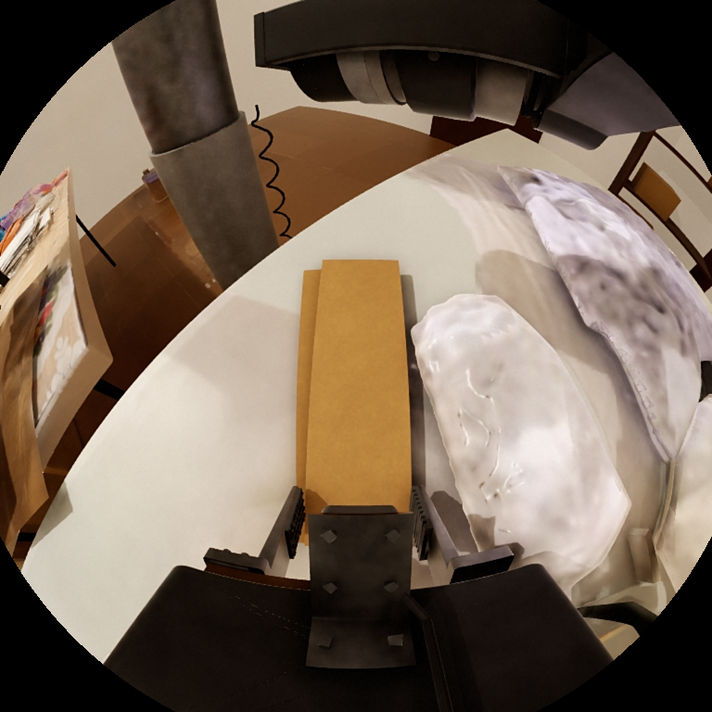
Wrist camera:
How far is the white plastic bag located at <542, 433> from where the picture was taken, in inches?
The depth is 4.7 in.
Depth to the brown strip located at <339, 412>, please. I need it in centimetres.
17.0 cm or so.
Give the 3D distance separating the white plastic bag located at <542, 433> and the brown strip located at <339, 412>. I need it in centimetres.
It comes to 12.1 cm.
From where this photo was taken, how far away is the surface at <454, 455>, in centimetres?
Roughly 14.1 cm from the viewpoint.
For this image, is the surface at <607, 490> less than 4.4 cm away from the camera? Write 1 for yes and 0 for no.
0
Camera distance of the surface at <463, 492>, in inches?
I'd estimate 5.2 in.
